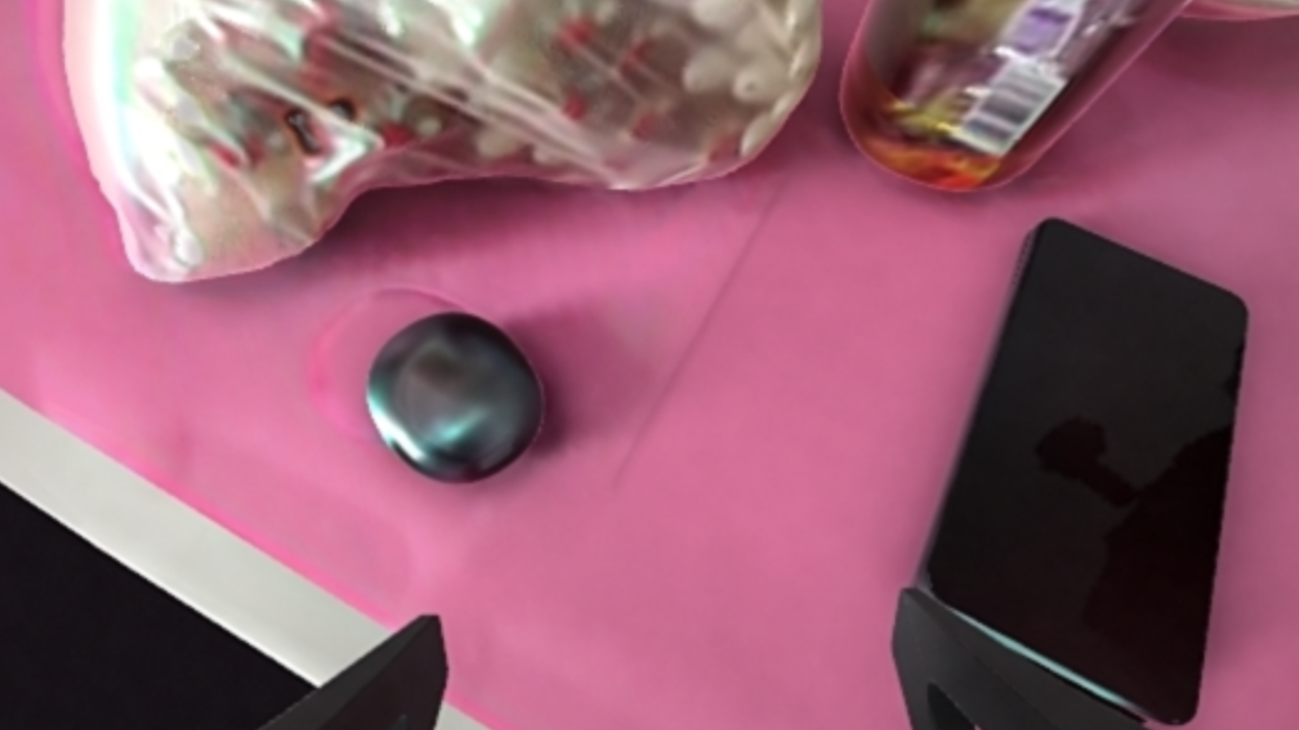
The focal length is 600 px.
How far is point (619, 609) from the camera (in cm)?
18.0
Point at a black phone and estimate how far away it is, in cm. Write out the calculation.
Pixel: (1095, 511)
Endpoints: (965, 422), (1223, 510)
Apparent size = sqrt((1223 - 965)**2 + (510 - 422)**2) = 273 px
True size ~ 8.3 cm
Depth = focal length * true size / apparent size = 600 * 8.3 / 273 = 18.2 cm
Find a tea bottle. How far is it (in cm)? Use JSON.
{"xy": [1018, 8], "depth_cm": 17.1}
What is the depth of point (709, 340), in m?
0.218
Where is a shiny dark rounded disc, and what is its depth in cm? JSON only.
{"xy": [474, 422], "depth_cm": 17.9}
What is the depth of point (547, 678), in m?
0.171
